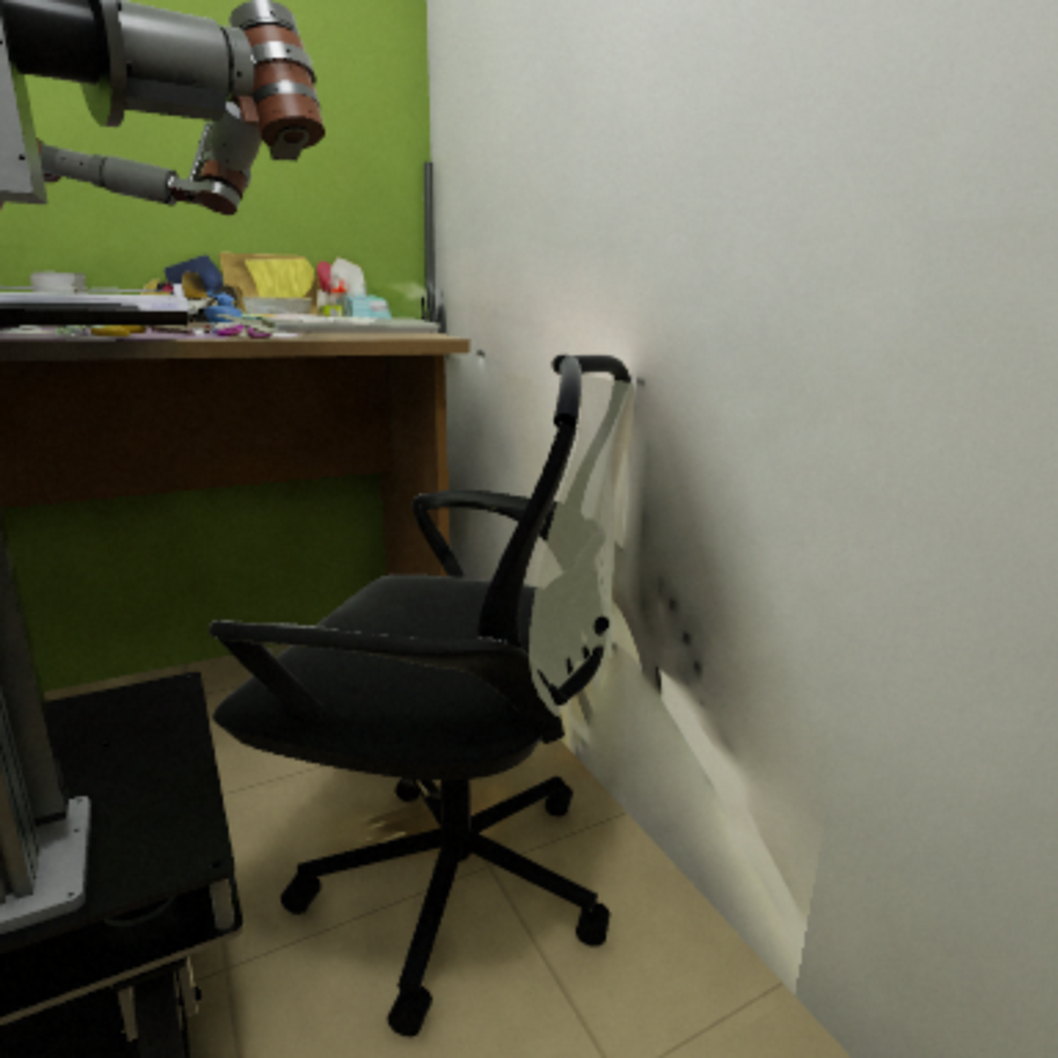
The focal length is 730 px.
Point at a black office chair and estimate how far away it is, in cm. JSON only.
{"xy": [406, 676], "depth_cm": 108.1}
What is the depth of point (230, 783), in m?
1.574
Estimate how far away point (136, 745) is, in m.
1.070
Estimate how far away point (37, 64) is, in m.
0.797
